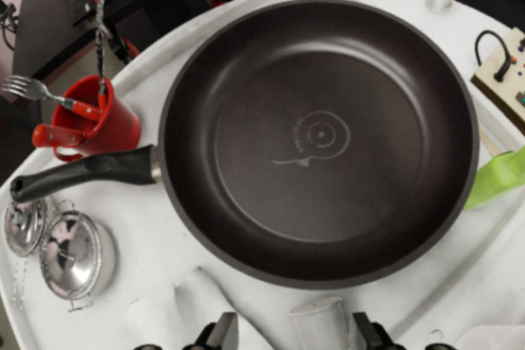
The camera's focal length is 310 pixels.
left/right shift for point x=418, y=178 (inches; count right as positive): 5
fingertips to the black frying pan at x=274, y=127 (inches): 9
point x=375, y=44 left/right of gripper: right
